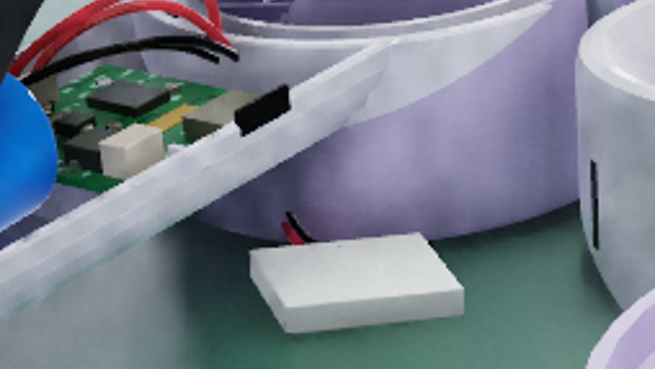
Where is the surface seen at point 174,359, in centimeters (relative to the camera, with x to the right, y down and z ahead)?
(-1.7, 1.9, 40.6)

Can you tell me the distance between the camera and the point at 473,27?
1.404 feet

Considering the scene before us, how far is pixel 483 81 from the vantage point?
43.1cm

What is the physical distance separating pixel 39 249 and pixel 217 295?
4.3 cm

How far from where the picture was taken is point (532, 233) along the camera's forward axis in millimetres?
441

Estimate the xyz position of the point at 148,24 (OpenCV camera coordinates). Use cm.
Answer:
(-2.2, -1.9, 44.5)

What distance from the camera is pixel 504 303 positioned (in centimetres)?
41.8

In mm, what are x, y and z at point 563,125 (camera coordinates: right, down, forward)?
(28, -7, 438)

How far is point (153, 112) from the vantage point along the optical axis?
1.393 feet

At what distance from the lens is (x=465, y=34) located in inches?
16.84

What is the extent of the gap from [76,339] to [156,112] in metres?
0.029

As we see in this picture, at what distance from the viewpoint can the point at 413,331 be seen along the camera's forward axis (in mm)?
411

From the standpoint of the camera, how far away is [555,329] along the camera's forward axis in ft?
1.343

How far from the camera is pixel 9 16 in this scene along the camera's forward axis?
38.5 centimetres

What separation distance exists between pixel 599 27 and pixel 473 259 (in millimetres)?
31

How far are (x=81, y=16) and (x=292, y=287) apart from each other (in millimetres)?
40

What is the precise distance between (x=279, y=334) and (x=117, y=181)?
0.025m

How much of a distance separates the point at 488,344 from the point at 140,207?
1.62 inches
